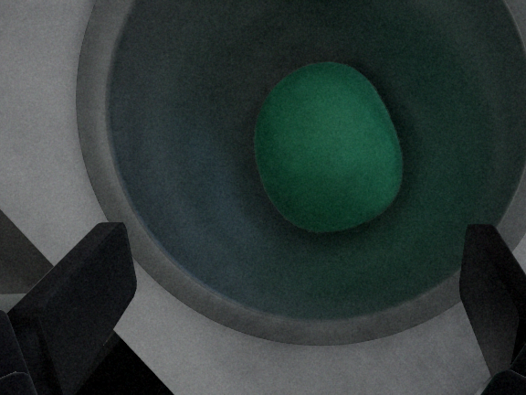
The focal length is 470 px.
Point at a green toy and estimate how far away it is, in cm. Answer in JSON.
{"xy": [320, 132], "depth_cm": 16.1}
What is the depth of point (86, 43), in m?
0.152
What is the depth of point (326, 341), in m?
0.179
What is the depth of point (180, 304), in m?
0.178
